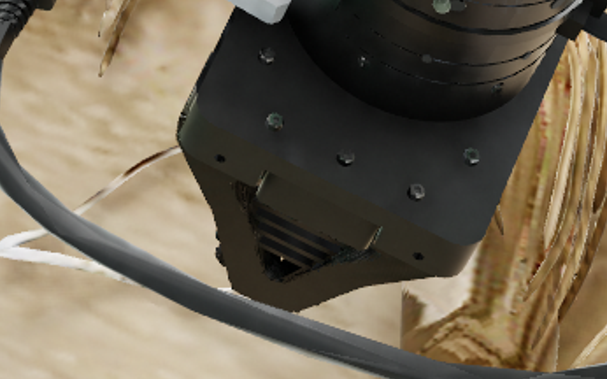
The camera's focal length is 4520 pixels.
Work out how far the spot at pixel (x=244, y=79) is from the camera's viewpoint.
0.919 metres
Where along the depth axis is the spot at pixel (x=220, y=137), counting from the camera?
0.913 metres
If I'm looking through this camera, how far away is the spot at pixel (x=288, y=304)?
1.006 metres
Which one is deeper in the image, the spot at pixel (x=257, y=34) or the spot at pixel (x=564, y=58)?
The spot at pixel (x=564, y=58)
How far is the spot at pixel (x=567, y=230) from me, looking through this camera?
1.028 metres
